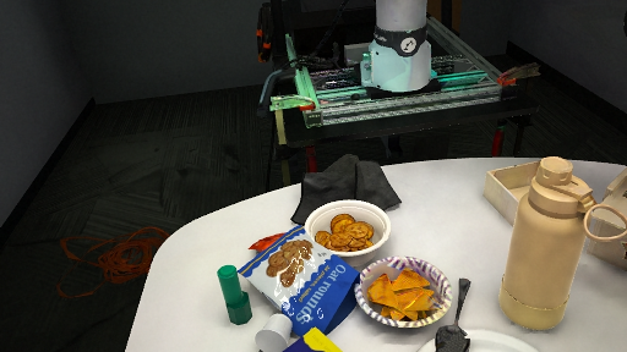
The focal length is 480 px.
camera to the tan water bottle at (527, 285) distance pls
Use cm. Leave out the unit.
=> 67.6
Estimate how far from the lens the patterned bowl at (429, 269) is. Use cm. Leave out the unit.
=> 78.9
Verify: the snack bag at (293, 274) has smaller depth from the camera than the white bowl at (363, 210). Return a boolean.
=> True
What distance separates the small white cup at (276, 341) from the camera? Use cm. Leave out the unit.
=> 69.9
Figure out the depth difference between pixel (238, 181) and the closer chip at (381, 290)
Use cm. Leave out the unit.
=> 169.7
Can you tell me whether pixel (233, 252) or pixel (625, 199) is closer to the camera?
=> pixel (625, 199)
